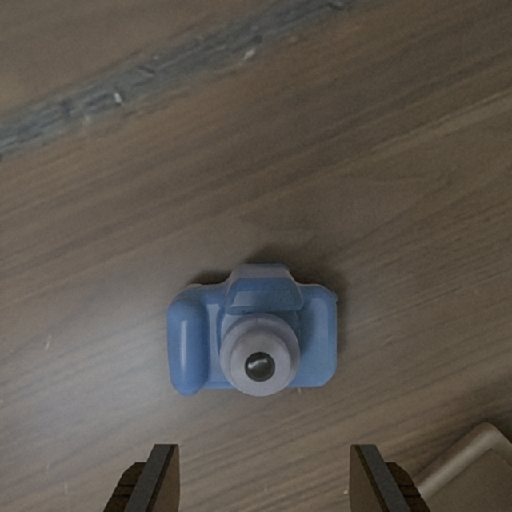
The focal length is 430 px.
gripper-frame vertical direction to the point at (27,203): up
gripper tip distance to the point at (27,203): 17.6 centimetres
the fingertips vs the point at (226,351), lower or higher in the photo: lower
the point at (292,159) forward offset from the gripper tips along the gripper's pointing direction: 9.8 centimetres
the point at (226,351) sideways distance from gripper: left by 1.6 centimetres
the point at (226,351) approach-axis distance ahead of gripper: 6.3 centimetres
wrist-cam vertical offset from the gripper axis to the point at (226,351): up by 1.8 centimetres
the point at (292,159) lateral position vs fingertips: right by 1.6 centimetres
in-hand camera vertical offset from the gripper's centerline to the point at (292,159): up by 10.6 centimetres
